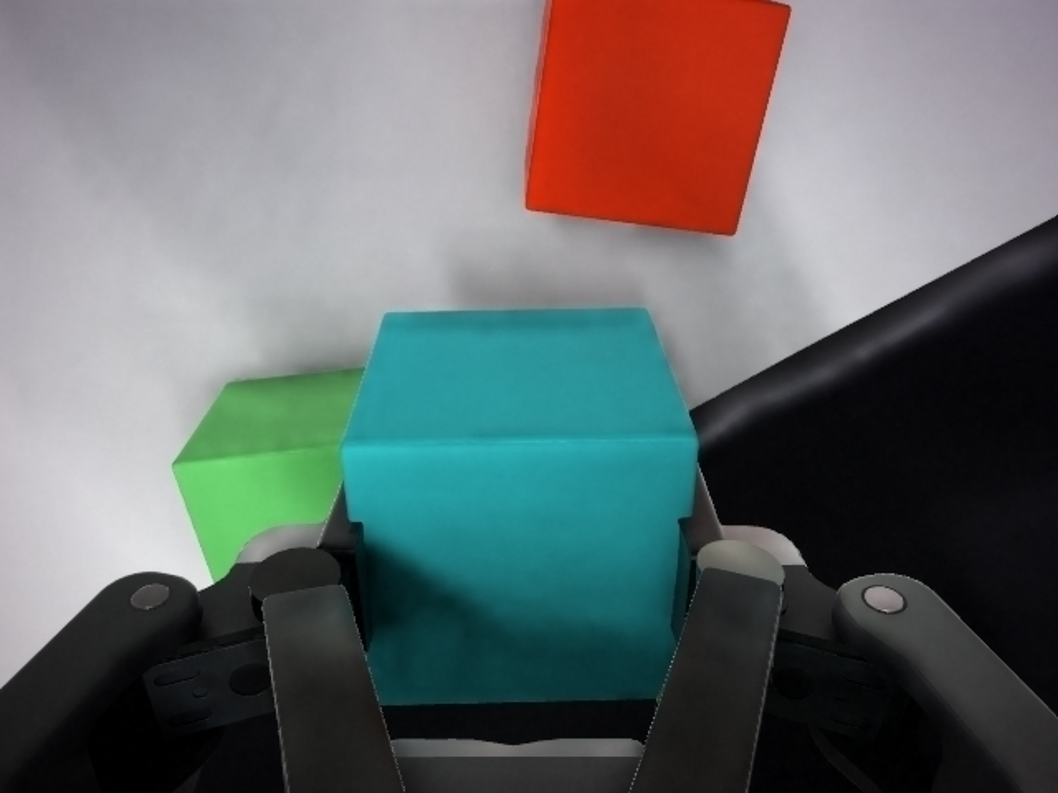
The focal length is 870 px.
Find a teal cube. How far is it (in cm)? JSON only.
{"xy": [485, 438], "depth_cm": 13.1}
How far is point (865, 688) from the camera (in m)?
0.117
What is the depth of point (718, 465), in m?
0.357
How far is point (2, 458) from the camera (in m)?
0.312
